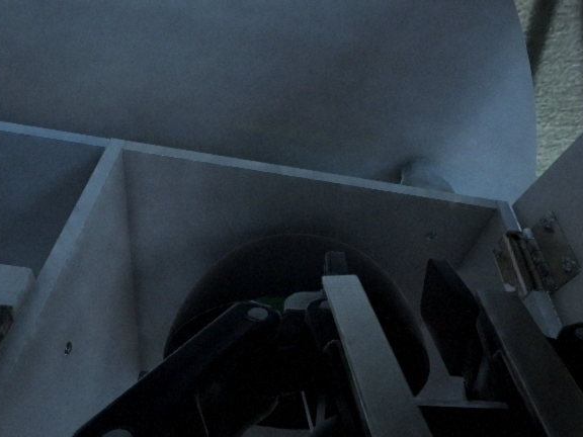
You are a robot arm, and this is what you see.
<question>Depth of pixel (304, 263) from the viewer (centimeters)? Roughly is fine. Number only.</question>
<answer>28</answer>
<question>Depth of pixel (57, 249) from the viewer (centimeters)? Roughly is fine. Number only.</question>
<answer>23</answer>
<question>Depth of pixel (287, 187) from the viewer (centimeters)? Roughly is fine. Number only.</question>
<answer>31</answer>
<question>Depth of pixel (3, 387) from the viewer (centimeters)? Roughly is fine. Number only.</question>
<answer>18</answer>
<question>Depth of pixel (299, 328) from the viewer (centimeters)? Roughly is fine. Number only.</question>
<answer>12</answer>
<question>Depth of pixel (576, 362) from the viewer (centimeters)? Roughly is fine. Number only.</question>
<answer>12</answer>
